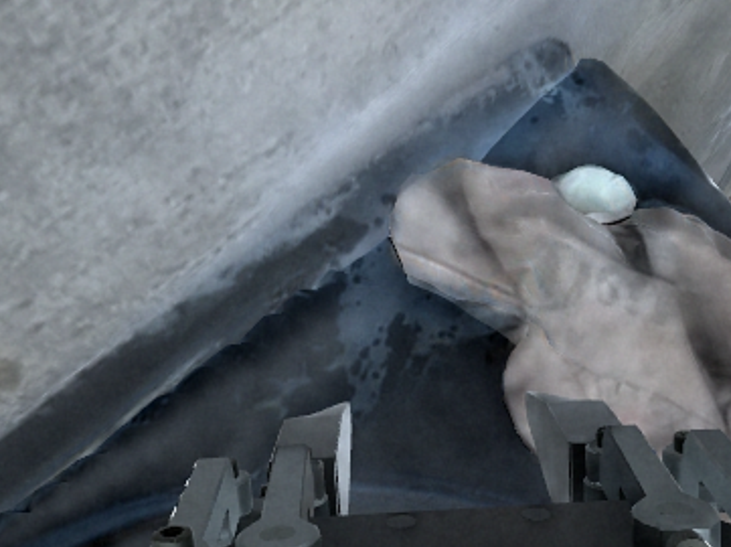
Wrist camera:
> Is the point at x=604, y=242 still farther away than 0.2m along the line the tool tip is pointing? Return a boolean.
False
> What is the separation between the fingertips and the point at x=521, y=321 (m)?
Approx. 0.096m.
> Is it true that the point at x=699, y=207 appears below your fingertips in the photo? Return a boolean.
False.
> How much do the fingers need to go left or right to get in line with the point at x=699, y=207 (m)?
0.108m to the right.
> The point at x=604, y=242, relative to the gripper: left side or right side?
Right.
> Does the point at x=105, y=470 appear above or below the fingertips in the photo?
Below.
